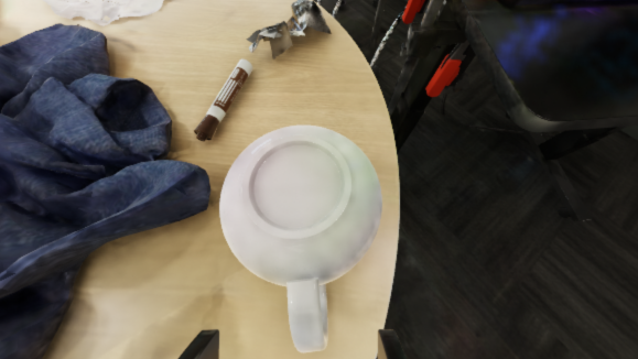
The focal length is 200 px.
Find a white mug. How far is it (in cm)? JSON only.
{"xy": [324, 199], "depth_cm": 11.9}
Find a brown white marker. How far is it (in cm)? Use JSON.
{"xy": [240, 68], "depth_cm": 25.8}
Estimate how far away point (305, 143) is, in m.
0.13
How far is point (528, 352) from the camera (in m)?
0.73
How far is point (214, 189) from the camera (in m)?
0.21
